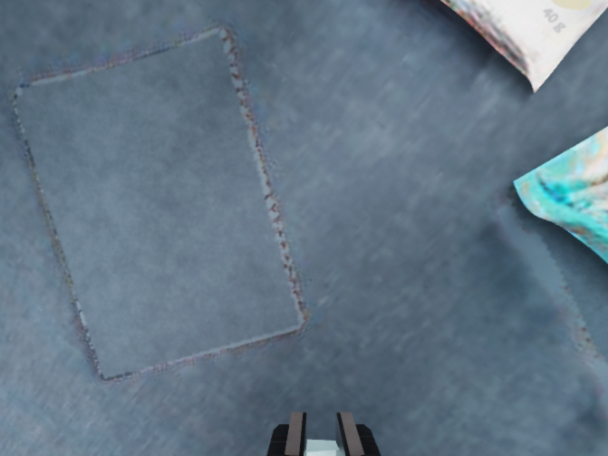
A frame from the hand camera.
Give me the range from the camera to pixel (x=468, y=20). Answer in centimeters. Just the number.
22.0
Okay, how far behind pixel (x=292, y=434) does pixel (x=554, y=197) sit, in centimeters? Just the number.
9.0
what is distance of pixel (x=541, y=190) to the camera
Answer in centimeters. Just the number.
22.2
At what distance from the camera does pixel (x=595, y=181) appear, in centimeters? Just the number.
21.0
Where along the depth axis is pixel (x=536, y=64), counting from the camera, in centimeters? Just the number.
22.0
